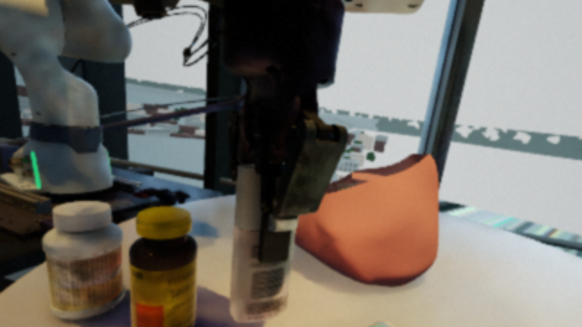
Question: Looking at this photo, what's the depth of the white pill bottle near (88,255)?
[1] 15.8 centimetres
[2] 10.1 centimetres
[3] 24.8 centimetres
Answer: [3] 24.8 centimetres

Question: Looking at this photo, what's the depth of the white container near (252,280)?
[1] 20.1 centimetres
[2] 42.9 centimetres
[3] 91.6 centimetres
[4] 195.5 centimetres
Answer: [1] 20.1 centimetres

Question: Looking at this photo, what's the depth of the brown bottle near (175,308)?
[1] 53.5 centimetres
[2] 22.6 centimetres
[3] 14.6 centimetres
[4] 34.8 centimetres
Answer: [2] 22.6 centimetres

